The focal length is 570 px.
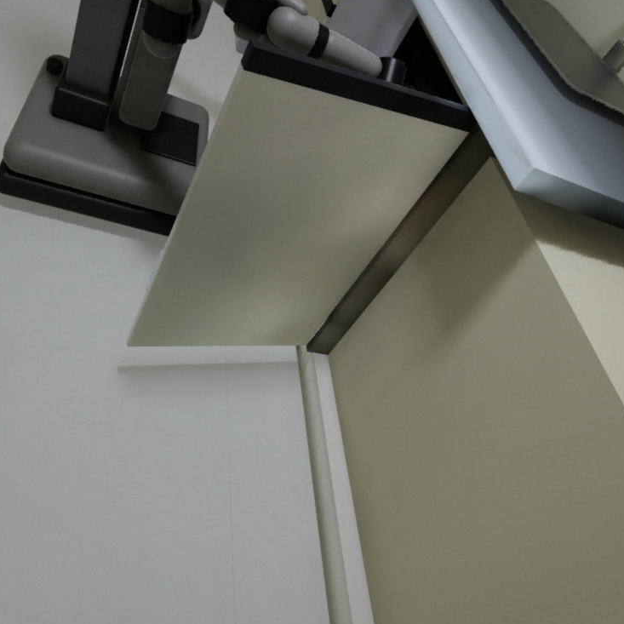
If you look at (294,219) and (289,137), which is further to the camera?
(294,219)

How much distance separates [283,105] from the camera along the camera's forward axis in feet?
2.725

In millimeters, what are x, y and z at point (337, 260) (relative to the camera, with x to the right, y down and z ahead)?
(53, -109, 1193)

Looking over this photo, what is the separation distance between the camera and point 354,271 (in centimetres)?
124.8

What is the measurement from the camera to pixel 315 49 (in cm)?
99.4

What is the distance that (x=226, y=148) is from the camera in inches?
34.19

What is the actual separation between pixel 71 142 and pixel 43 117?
10.0cm

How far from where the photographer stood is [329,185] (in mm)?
999

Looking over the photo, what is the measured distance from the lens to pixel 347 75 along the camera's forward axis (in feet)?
2.676

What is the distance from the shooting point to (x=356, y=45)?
1024 millimetres

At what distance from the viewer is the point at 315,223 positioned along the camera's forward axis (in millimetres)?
1075

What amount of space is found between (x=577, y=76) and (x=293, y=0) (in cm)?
63.4

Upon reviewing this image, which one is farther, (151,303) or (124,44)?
(124,44)

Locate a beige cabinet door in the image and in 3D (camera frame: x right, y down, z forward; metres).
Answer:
(308, 136), at (-0.006, -0.279, 0.894)

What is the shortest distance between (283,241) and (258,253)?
53 mm

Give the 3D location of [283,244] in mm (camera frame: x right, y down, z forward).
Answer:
(-56, -130, 1100)

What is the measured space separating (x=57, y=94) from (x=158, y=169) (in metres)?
0.288

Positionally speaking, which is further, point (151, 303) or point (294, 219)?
point (151, 303)
